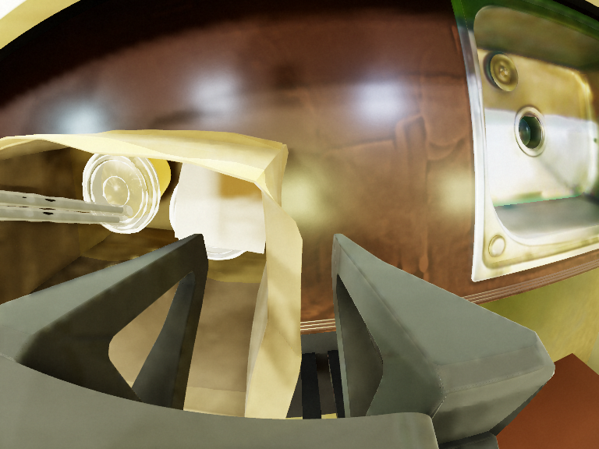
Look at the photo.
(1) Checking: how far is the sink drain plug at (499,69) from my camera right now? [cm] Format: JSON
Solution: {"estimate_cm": 46.2}
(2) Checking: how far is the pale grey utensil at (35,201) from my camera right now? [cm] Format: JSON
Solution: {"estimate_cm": 15.1}
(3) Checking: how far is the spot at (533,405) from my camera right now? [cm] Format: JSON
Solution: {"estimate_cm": 112.7}
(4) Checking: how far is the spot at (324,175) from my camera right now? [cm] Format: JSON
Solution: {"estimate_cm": 33.9}
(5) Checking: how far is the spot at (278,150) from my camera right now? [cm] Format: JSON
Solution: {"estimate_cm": 22.8}
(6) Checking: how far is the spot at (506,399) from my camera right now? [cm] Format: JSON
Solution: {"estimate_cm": 2.9}
